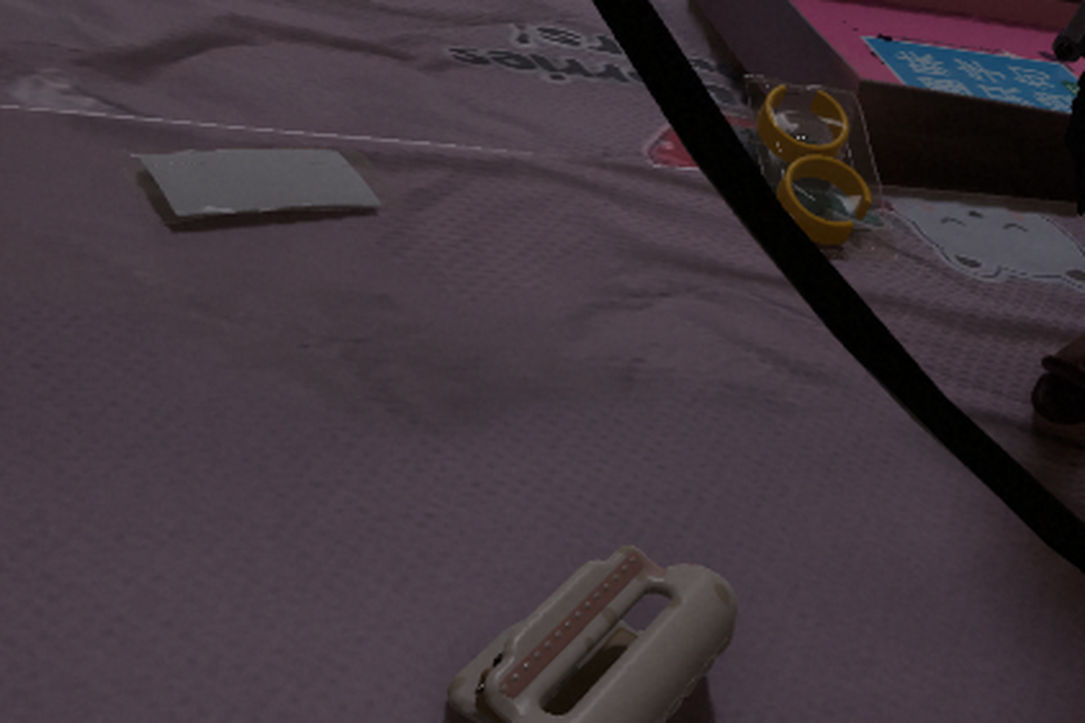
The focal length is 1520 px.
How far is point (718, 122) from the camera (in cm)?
17.0
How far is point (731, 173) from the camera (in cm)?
16.9
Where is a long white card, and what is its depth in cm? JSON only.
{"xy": [345, 181], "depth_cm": 53.0}
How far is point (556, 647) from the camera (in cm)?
32.8
